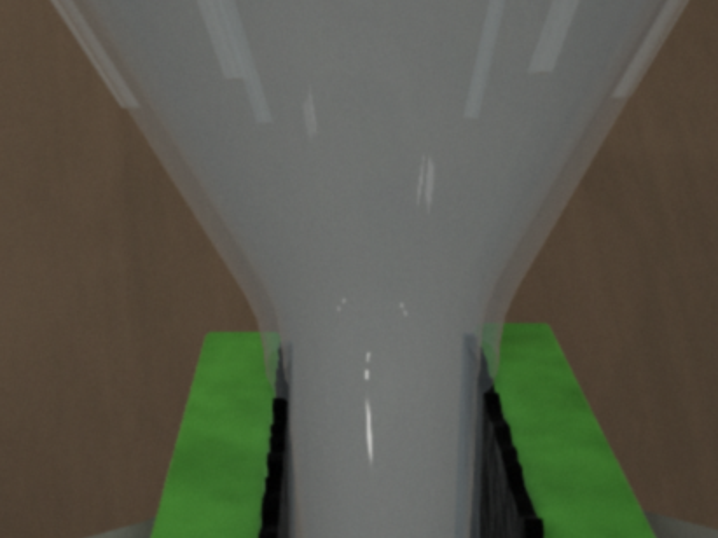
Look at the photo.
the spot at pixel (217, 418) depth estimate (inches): 3.2
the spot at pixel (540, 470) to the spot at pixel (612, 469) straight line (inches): 0.2
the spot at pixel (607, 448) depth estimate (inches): 3.0
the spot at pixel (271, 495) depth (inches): 2.8
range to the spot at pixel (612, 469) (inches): 2.8
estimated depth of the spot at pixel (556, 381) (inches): 3.3
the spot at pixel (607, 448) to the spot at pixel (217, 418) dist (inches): 1.1
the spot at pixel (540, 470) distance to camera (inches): 2.8
